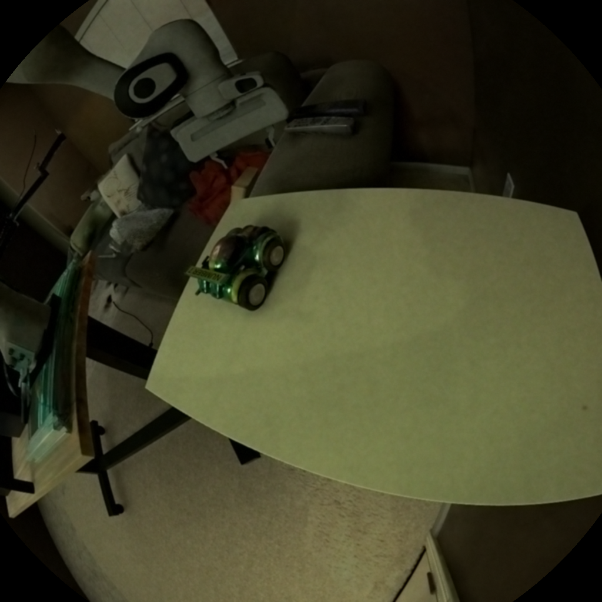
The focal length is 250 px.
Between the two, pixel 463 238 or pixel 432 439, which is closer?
pixel 432 439

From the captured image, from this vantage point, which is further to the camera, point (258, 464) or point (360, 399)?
point (258, 464)

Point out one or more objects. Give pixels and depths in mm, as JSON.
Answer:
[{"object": "grey remote control", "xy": [335, 126], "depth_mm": 409}, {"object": "grey pillow", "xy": [139, 223], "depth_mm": 934}, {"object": "small green car", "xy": [264, 246], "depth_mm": 207}]

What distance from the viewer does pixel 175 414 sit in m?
0.903

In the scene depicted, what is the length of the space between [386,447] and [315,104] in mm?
654

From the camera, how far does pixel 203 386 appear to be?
198 millimetres

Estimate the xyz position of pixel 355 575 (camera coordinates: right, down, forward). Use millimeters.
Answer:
(191, 962, 497)

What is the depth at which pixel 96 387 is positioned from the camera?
138.0 cm

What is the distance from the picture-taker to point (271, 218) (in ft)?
0.875

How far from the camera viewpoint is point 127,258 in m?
1.213

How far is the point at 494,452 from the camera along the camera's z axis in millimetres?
104

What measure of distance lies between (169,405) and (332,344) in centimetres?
124.4

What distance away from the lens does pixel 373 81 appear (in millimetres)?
561

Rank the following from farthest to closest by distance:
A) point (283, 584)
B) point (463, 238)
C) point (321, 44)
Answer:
point (321, 44) → point (283, 584) → point (463, 238)

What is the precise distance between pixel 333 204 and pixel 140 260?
3.668 feet

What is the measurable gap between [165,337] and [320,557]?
0.961 m

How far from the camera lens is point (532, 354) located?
119 millimetres

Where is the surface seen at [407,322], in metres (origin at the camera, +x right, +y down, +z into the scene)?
(0.074, 0.015, 0.166)
